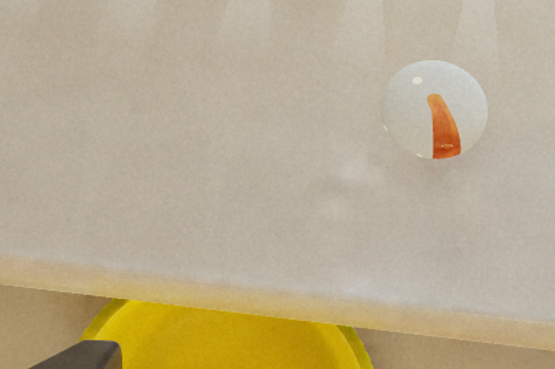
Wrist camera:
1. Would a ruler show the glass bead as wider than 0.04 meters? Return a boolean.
false
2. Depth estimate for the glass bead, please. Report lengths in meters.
0.157 meters
